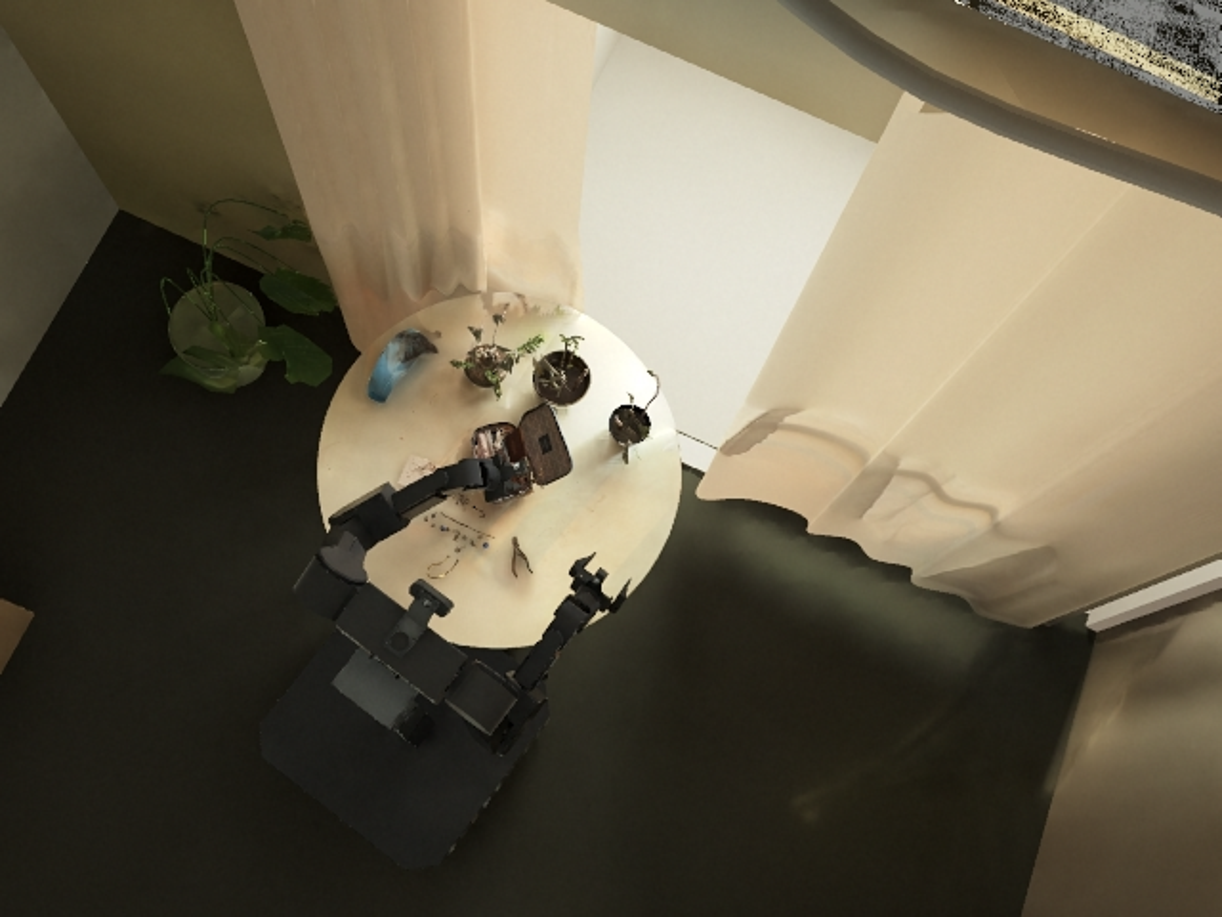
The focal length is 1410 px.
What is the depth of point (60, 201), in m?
3.995
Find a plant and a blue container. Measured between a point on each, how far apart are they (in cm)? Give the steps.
Plant: pixel (484, 367), depth ≈ 349.6 cm
Blue container: pixel (398, 358), depth ≈ 352.6 cm
Gap across the image ≈ 21.9 cm
Depth gap = 352.6 - 349.6 = 3.0 cm
Straight-line distance = sqrt(gap across the image^2 + depth gap^2) = sqrt(21.9^2 + 3.0^2) = 22.1 cm
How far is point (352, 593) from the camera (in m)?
2.925
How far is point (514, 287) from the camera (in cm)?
366.6
